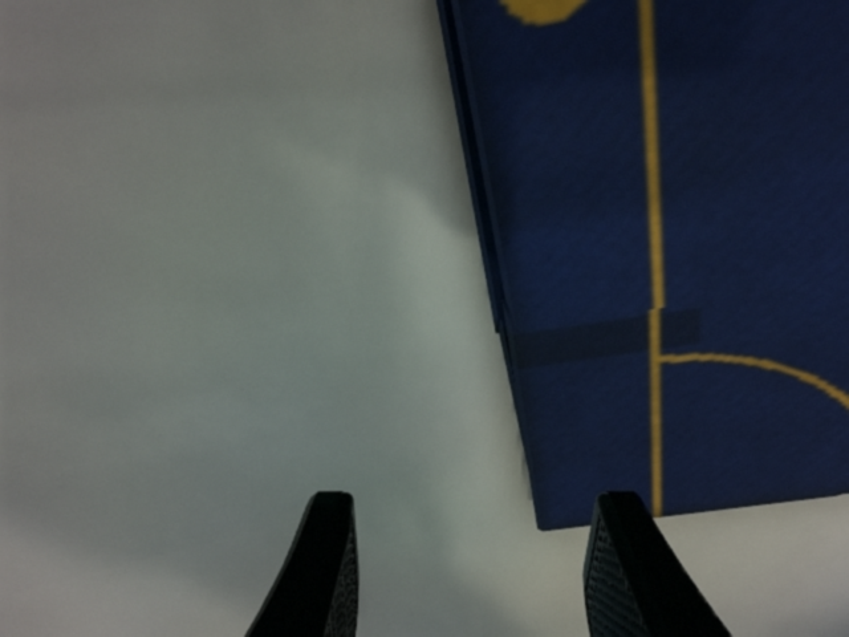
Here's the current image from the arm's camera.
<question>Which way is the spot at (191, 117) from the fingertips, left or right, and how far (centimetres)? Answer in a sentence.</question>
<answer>To be in line with the spot at (191, 117), the fingertips should slide 5.1 centimeters left.</answer>
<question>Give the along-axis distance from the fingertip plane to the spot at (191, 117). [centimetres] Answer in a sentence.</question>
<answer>Along where the gripper points, the separation between its tips and the spot at (191, 117) is 6.1 centimeters.</answer>
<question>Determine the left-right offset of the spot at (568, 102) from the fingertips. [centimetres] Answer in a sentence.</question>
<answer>The side-to-side move that centers the gripper on the spot at (568, 102) is 1.7 centimeters right.</answer>
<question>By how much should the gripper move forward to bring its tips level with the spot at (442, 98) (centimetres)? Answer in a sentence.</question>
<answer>Along where the gripper points, the separation between its tips and the spot at (442, 98) is 6.1 centimeters.</answer>
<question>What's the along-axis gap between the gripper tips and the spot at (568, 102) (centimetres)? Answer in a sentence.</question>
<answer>Along the gripper's pointing direction, the spot at (568, 102) lies ahead of the fingertips by 5.2 centimeters.</answer>
